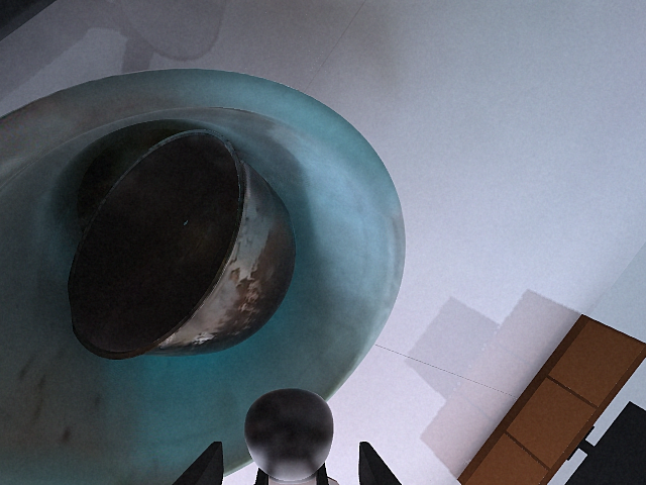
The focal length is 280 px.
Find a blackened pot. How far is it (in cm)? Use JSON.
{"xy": [171, 300], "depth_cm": 43.1}
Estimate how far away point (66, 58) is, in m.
0.32
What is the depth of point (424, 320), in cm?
105.2
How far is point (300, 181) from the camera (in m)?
0.34
